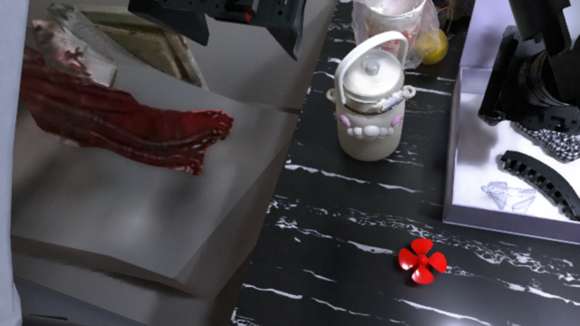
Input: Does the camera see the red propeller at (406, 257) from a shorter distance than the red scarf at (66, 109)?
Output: yep
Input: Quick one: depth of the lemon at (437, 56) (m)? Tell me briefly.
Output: Roughly 0.644 metres.
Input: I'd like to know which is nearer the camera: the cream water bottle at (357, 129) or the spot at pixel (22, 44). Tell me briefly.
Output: the spot at pixel (22, 44)
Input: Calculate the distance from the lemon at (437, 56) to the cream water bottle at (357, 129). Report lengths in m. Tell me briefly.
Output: Estimated: 0.227 metres.
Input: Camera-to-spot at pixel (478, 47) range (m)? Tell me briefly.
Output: Roughly 0.565 metres from the viewpoint.
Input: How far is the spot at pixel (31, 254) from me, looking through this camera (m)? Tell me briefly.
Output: Roughly 1.135 metres.
